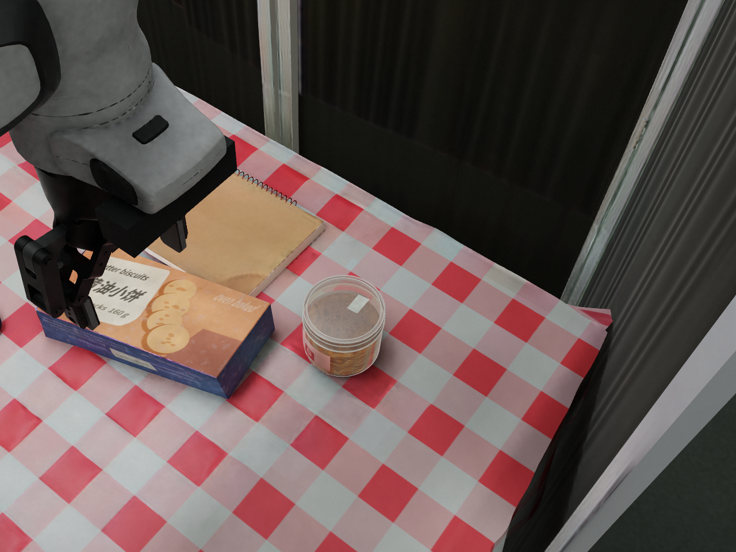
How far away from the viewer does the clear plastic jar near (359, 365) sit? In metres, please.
0.813m
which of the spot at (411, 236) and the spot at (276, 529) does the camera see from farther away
the spot at (411, 236)
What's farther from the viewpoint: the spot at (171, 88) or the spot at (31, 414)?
the spot at (31, 414)
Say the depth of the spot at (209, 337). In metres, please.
0.789m
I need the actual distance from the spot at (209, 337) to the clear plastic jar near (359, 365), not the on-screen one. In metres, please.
0.152m
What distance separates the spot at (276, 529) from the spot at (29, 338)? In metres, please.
0.331m
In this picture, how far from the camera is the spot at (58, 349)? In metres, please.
0.825m
